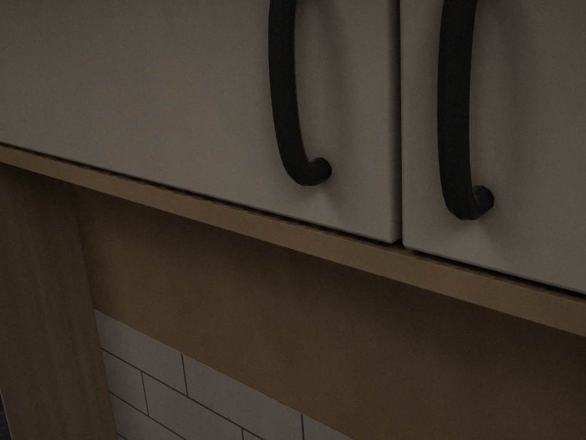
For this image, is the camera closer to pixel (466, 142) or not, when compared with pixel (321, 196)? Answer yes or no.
yes

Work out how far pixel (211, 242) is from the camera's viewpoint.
37.0 cm

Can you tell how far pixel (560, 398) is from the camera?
25.4 cm

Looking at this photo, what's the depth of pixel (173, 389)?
44.7 cm

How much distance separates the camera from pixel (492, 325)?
26.4 cm

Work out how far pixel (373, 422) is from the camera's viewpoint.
32.7 cm

